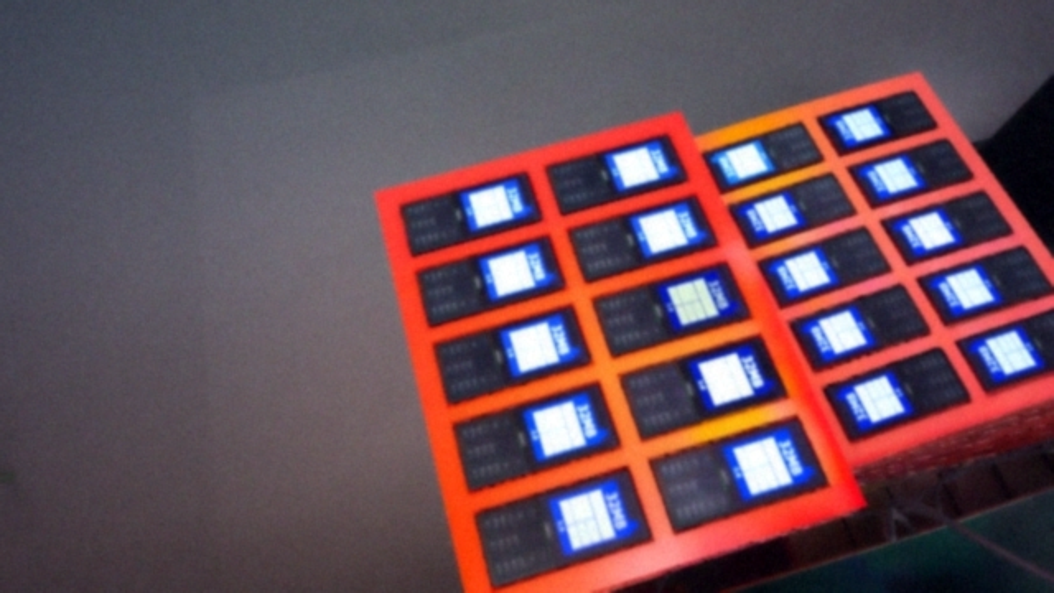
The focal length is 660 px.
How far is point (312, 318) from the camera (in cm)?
154.1
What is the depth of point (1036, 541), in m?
0.603
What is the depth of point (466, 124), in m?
1.749
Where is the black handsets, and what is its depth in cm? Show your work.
Location: (562, 532)
Opposite edges: (482, 551), (641, 502)
Size in pixels = sqrt((641 - 482)^2 + (551 - 502)^2) = 166 px
True size: about 13.4 cm
Depth = focal length * true size / size in pixels = 660 * 13.4 / 166 = 53.3 cm
